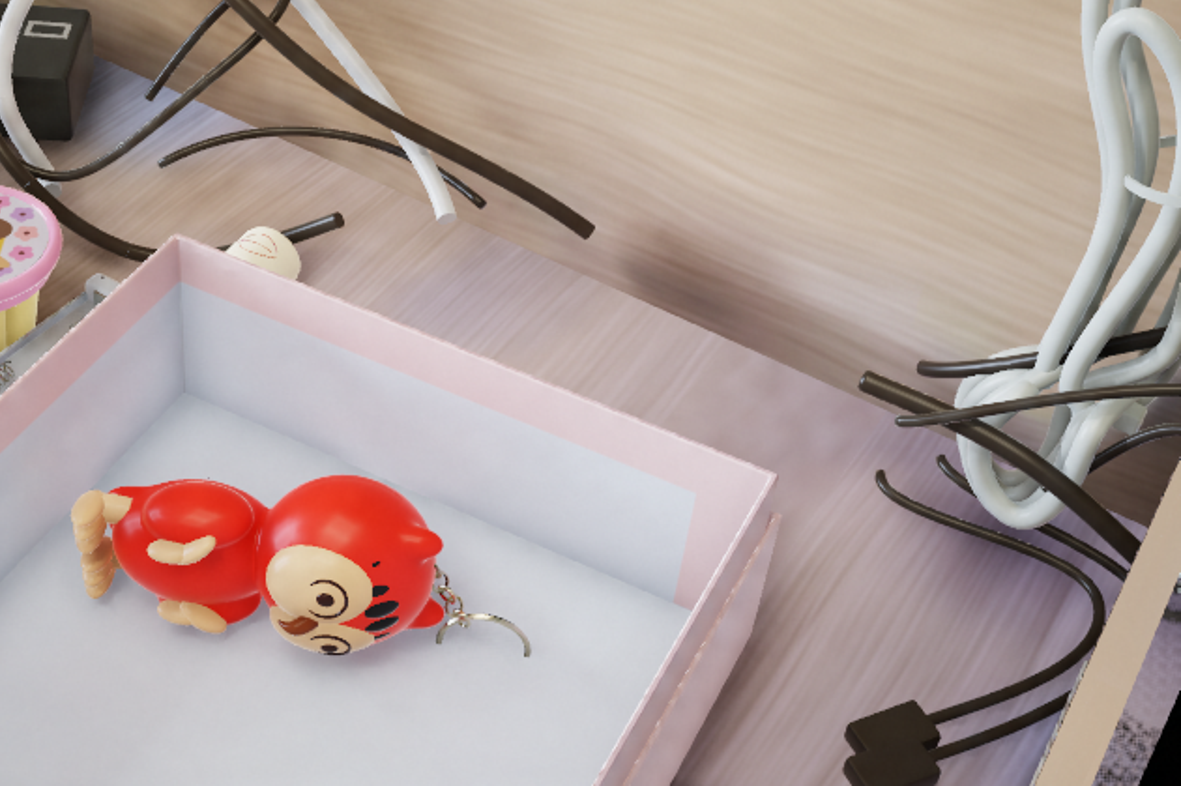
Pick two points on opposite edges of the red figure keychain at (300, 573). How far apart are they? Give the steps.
True span: about 4.4 cm
Edges: (300, 647), (302, 484)
Span in pixels = sqrt((302 - 300)^2 + (647 - 484)^2) = 163 px
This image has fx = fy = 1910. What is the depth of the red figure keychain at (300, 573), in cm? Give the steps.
Distance = focal length * true span / span in pixels = 1910 * 4.4 / 163 = 51.6 cm
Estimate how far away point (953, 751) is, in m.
0.519
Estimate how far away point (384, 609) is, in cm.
50.6
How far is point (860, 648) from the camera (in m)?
0.550
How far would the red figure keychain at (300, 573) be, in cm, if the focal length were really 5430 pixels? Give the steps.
Distance = focal length * true span / span in pixels = 5430 * 4.4 / 163 = 146.6 cm
